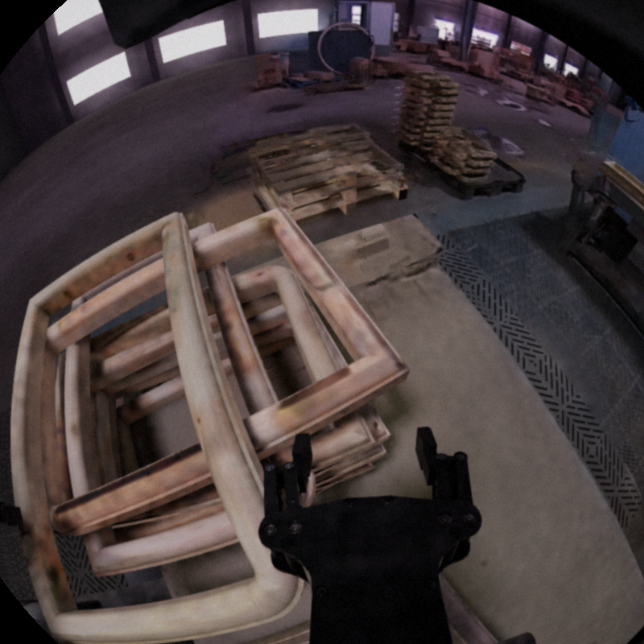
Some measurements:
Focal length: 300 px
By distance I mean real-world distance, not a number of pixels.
[request] Distance of point <261, 563> relative to point <305, 551>? Tell me briefly.
[reply] 10 cm
[request] Where along the depth axis is point <305, 551>, counting from the camera? Answer in a sentence.
[reply] That's 9 cm.
[request] Which is the more distant of point <318, 546> and point <125, 373>? Answer in a sentence.
[reply] Point <125, 373> is the more distant one.
[request] Range to point <364, 341>? Tell me briefly.
[reply] Somewhere near 29 cm.
